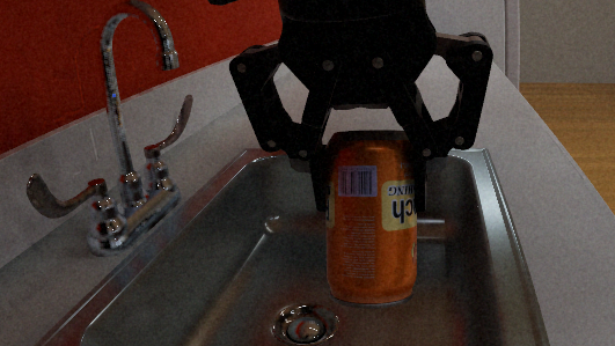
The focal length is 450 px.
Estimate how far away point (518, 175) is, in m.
0.512
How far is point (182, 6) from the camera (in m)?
0.783
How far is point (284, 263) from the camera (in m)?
0.580
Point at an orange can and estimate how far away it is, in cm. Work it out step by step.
Location: (379, 254)
Edge pixels: (371, 129), (371, 308)
Size in pixels = 308 - 129 = 179 px
Real size ≈ 10.3 cm
Distance from the camera = focal length · real size / size in pixels = 450 · 10.3 / 179 = 25.9 cm
